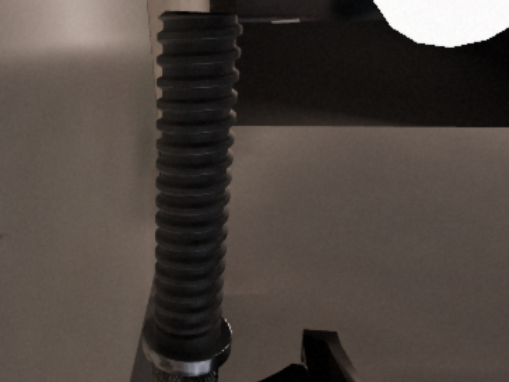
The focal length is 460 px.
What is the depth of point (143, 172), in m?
0.79
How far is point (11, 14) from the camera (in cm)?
33.4
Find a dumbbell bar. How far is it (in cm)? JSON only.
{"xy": [182, 371], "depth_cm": 15.6}
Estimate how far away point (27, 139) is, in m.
0.36
